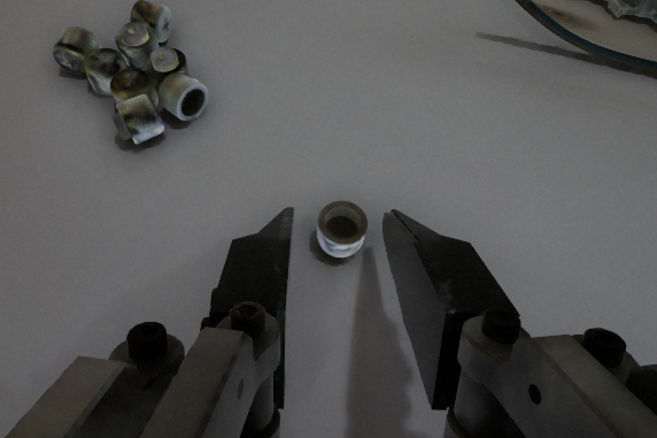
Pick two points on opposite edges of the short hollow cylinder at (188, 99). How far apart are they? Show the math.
Physical size ≈ 1.8 cm
Endpoints: (162, 80), (203, 110)
Size in the image = √((203 − 162)² + (110 − 80)²) = 51 px
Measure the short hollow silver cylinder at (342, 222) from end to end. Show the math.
Physical size ≈ 1.7 cm
Endpoints: (342, 201), (342, 257)
Size in the image = 257 − 201 = 56 px
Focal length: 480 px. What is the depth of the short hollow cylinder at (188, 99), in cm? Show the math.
Depth = focal length × physical size ÷ size in the image = 480 × 1.8 ÷ 51 = 16.9 cm
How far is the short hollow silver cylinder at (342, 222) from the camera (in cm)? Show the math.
Depth = focal length × physical size ÷ size in the image = 480 × 1.7 ÷ 56 = 14.6 cm
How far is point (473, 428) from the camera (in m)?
0.073
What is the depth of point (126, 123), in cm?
15.8
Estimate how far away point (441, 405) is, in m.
0.085
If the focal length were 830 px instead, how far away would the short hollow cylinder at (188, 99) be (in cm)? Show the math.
Depth = focal length × physical size ÷ size in the image = 830 × 1.8 ÷ 51 = 29.3 cm
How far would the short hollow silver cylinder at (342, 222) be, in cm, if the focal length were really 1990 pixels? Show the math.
Depth = focal length × physical size ÷ size in the image = 1990 × 1.7 ÷ 56 = 60.4 cm
